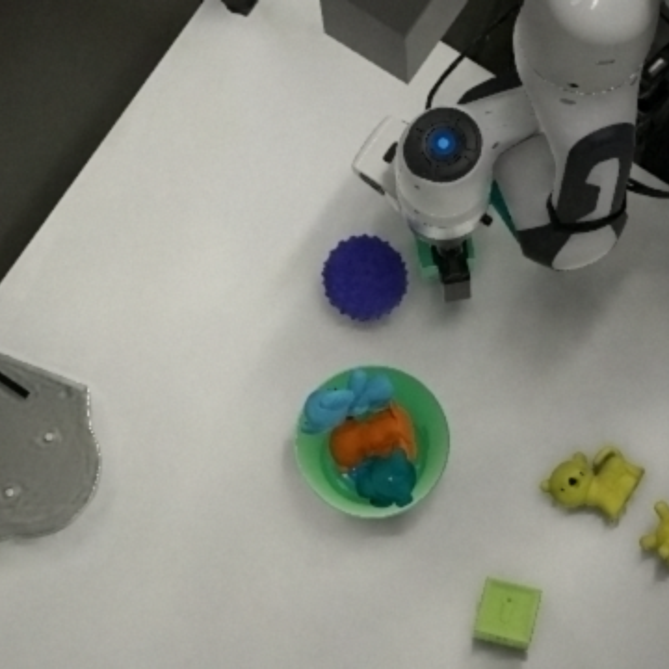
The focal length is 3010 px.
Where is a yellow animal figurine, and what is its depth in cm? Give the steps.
Location: (567, 476)
Endpoints: (565, 461), (627, 501)
Apparent size = √((627 - 565)² + (501 - 461)²) = 74 px
Physical size ≈ 7.2 cm
Depth = focal length × physical size / apparent size = 3010 × 7.2 / 74 = 292.9 cm
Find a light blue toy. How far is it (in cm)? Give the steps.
Location: (322, 407)
Endpoints: (304, 416), (390, 380)
Apparent size = √((390 - 304)² + (416 - 380)²) = 93 px
Physical size ≈ 9.1 cm
Depth = focal length × physical size / apparent size = 3010 × 9.1 / 93 = 294.5 cm
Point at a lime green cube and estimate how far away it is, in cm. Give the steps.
Location: (497, 614)
Endpoints: (500, 644), (514, 583)
Apparent size = √((514 - 500)² + (644 - 583)²) = 63 px
Physical size ≈ 6.2 cm
Depth = focal length × physical size / apparent size = 3010 × 6.2 / 63 = 296.2 cm
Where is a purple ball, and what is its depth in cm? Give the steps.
Location: (365, 285)
Endpoints: (327, 259), (403, 297)
Apparent size = √((403 - 327)² + (297 - 259)²) = 85 px
Physical size ≈ 8.4 cm
Depth = focal length × physical size / apparent size = 3010 × 8.4 / 85 = 297.5 cm
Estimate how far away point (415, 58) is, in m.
1.31
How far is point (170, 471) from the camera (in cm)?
301.6
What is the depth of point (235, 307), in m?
3.05
